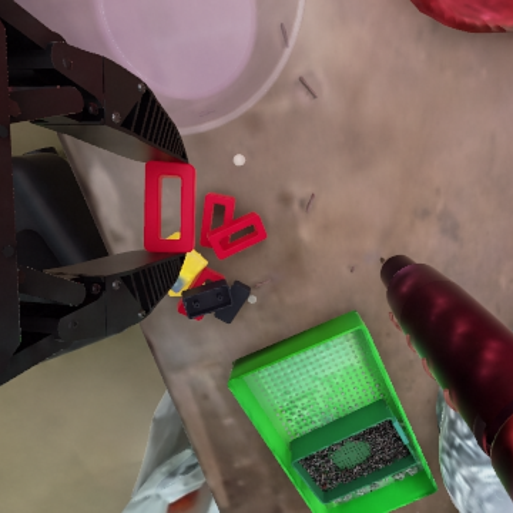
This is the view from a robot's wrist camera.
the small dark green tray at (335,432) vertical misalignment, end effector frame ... 23.0 cm down
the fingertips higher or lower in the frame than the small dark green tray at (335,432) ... higher
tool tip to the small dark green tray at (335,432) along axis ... 16.8 cm
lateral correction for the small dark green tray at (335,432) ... 8.6 cm right
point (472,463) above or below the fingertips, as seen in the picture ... below
